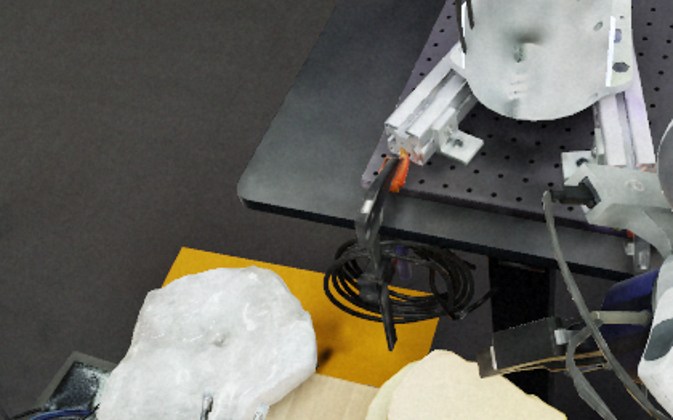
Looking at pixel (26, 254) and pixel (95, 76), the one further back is pixel (95, 76).
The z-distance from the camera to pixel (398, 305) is 3 ft.
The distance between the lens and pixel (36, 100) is 8 ft.
